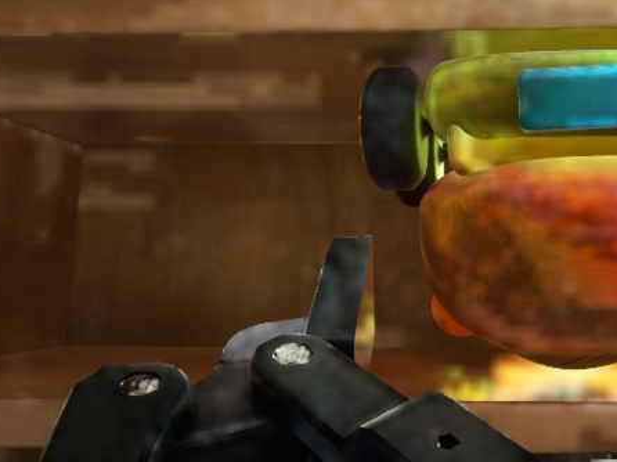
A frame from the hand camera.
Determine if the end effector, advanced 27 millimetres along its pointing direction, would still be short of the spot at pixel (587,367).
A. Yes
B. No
B
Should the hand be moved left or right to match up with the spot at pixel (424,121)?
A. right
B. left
B
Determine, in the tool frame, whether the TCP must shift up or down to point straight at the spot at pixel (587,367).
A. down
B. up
A
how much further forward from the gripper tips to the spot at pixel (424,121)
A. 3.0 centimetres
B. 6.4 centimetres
A
